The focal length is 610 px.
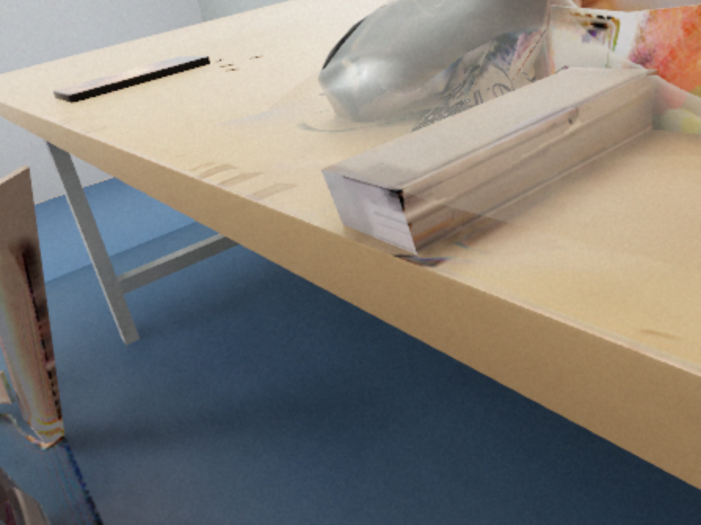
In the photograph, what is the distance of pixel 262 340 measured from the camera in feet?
5.08

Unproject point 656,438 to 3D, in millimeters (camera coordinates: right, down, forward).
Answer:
(59, 34, 123)

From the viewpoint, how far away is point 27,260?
105.4cm

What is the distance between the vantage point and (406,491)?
1048 mm

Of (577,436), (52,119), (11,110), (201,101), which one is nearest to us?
(201,101)

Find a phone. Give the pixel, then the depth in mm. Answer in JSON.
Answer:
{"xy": [119, 82], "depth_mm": 638}

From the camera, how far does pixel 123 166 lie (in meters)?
0.38

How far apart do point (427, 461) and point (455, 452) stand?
0.179 ft

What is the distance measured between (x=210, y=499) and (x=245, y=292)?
796 millimetres

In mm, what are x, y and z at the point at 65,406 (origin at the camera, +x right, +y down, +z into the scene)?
(-694, 351, 1422)

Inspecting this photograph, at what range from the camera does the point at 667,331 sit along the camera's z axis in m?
0.12

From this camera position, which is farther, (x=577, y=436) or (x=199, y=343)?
(x=199, y=343)

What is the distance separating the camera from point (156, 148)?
1.158 ft

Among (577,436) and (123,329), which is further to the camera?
(123,329)

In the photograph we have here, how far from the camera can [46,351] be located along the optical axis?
46.22 inches

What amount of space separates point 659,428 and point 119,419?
1.40m

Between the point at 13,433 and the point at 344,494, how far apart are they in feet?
2.73

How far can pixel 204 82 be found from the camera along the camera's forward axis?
568mm
